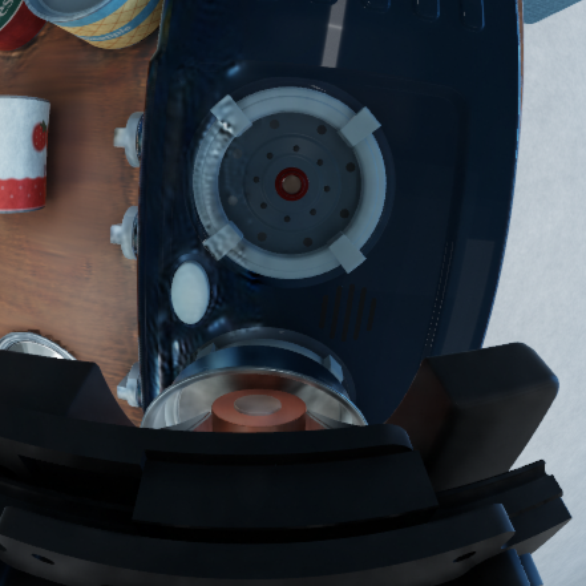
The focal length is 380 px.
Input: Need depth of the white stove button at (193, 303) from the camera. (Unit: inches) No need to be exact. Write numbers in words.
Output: Seven inches.
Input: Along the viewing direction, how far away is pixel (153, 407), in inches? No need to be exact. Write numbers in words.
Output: Six inches.
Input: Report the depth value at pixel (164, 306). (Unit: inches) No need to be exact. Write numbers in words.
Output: Seven inches.
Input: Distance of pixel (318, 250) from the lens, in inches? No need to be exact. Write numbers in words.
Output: Six inches.
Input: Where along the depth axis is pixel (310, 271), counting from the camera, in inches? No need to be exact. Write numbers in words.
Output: Six inches.
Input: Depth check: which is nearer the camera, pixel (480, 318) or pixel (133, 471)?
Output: Pixel (133, 471).
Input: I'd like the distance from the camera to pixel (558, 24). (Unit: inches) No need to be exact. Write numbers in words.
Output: Twenty-eight inches.
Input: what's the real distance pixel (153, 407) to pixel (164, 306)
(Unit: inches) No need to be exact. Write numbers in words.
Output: Two inches.
